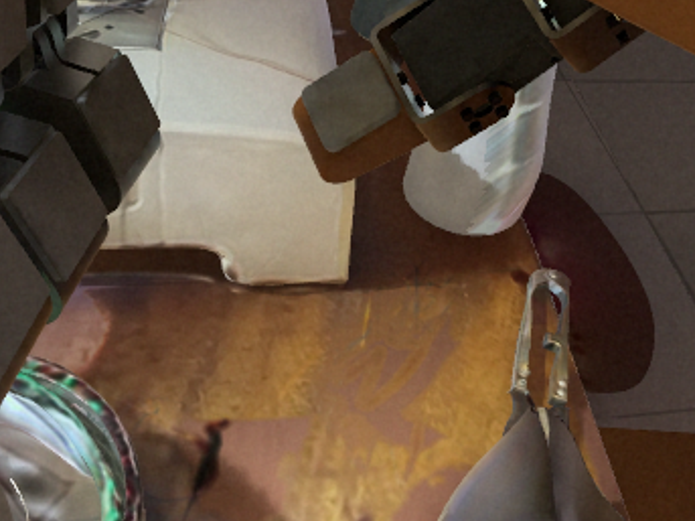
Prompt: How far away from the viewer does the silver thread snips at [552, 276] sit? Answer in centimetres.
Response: 39.1

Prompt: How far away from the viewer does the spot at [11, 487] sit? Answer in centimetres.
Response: 25.5

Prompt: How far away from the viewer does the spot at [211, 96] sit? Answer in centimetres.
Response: 32.4

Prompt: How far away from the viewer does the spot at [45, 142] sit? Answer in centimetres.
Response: 19.5

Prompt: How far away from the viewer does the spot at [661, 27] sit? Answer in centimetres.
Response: 9.5

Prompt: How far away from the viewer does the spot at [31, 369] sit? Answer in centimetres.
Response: 28.1

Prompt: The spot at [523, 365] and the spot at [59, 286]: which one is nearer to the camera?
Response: spot at [59, 286]

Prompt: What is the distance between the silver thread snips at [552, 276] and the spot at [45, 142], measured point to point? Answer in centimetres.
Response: 25.2

